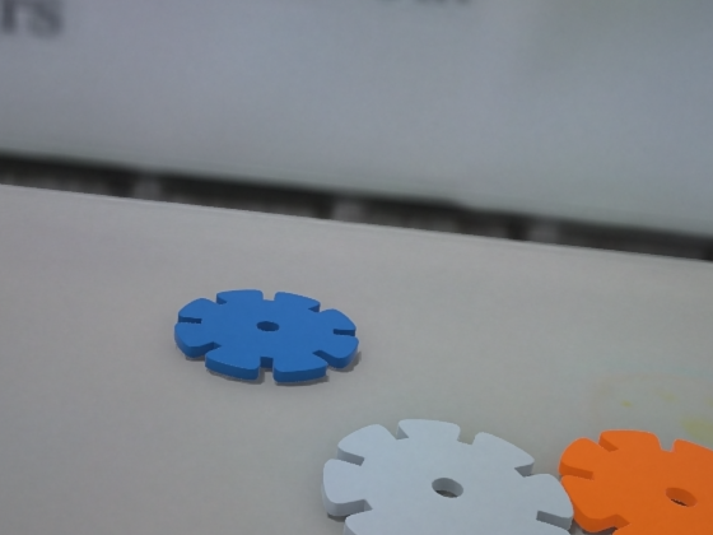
In this image, is the blue snowflake block near column 313, row 342 over 20 centimetres away from the camera?
Answer: no
Measure how far the blue snowflake block near column 313, row 342 and point column 441, row 441 are from each other. Answer in cm. Leave out the unit.
Answer: 3.4
depth check: point column 707, row 492 beyond point column 313, row 322?
Answer: no
Need depth of point column 441, row 441 from the camera. Answer in cm. Leave out the unit.
Answer: 11.7
Taking point column 618, row 485 as the closer one, how much farther is point column 220, row 317, in cm? Leave out the unit.
Answer: 3.3
